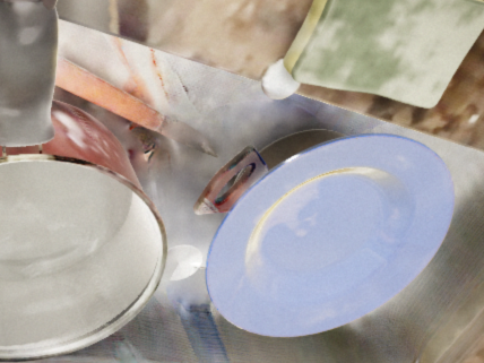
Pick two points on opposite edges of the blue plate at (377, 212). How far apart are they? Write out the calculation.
Physical size ~ 23.0 cm
Edge pixels: (217, 310), (442, 160)
Apparent size = sqrt((442 - 217)**2 + (310 - 160)**2) = 270 px
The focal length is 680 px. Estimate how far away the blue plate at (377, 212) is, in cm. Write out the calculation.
Depth = focal length * physical size / apparent size = 680 * 23.0 / 270 = 57.9 cm
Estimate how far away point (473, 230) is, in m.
0.70
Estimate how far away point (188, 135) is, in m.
0.56
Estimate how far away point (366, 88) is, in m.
0.39
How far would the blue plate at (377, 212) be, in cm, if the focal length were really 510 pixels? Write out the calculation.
Depth = focal length * physical size / apparent size = 510 * 23.0 / 270 = 43.4 cm
